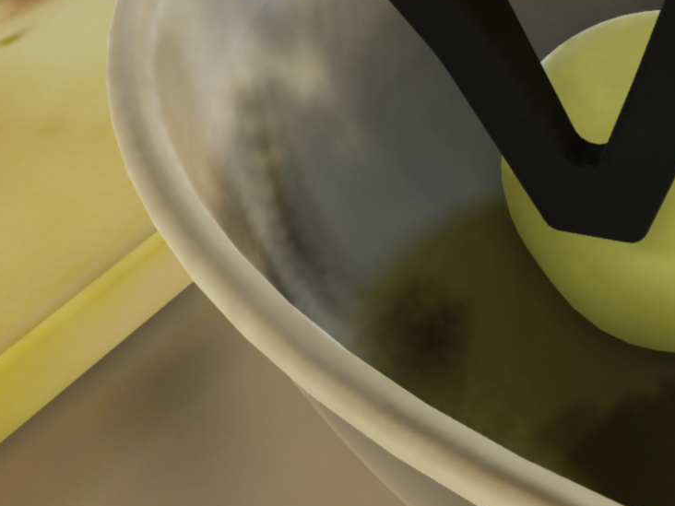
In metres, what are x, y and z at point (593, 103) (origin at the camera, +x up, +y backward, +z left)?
(0.023, -0.226, -0.040)

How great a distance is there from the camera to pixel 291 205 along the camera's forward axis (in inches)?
9.16

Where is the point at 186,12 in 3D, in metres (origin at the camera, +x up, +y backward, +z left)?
(0.037, -0.220, 0.023)

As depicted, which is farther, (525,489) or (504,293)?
(504,293)

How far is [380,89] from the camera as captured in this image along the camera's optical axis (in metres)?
0.268

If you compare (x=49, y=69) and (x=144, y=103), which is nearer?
(x=144, y=103)

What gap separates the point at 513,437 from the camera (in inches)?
8.70

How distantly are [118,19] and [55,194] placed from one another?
0.100 m

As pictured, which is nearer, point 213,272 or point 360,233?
point 213,272

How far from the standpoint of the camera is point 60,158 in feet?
1.002

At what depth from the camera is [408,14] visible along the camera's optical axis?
186 mm

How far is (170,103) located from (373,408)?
7.9 cm

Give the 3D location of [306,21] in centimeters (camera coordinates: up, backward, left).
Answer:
(4.1, -25.9, 0.6)

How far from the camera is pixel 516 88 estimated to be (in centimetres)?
19.0

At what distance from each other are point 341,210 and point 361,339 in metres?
0.032

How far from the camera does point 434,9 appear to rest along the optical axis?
0.600 feet

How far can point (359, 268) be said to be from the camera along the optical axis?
0.235 m

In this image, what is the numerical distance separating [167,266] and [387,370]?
78mm

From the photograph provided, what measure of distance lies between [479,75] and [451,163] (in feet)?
0.258

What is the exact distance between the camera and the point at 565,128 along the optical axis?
19.8 centimetres

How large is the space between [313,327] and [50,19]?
0.771 feet

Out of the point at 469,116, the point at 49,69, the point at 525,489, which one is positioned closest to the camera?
the point at 525,489

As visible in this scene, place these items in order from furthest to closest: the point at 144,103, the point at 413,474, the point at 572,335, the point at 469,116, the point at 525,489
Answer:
the point at 469,116, the point at 572,335, the point at 144,103, the point at 413,474, the point at 525,489
